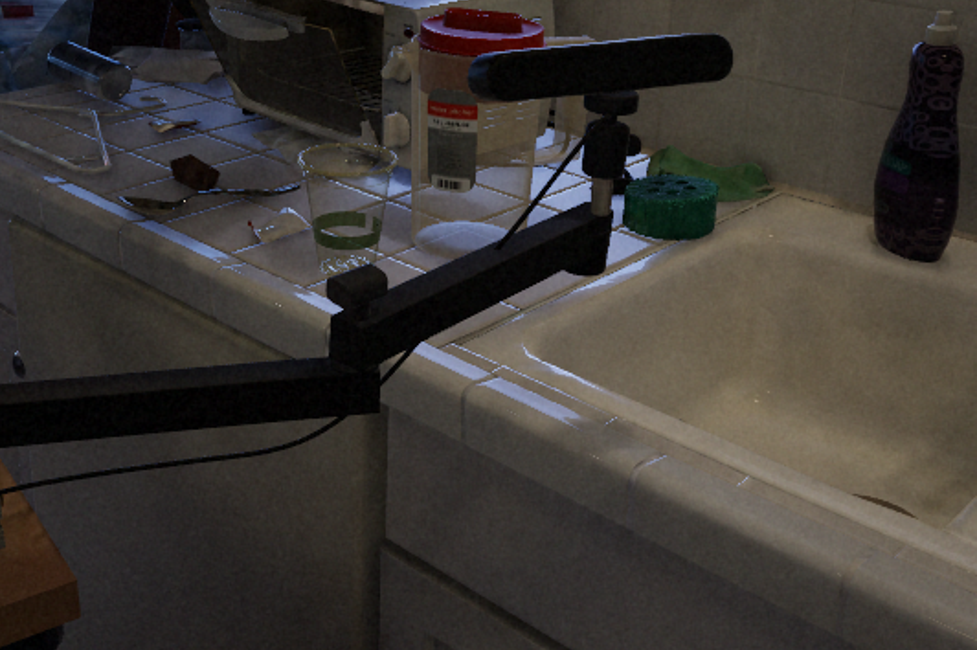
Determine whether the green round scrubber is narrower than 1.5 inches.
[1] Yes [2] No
2
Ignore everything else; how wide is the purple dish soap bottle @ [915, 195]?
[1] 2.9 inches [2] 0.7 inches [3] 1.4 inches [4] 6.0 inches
1
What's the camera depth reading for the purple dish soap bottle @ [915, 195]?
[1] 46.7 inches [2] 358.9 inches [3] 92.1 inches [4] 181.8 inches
1
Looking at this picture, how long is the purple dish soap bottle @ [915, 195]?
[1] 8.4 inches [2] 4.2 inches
1
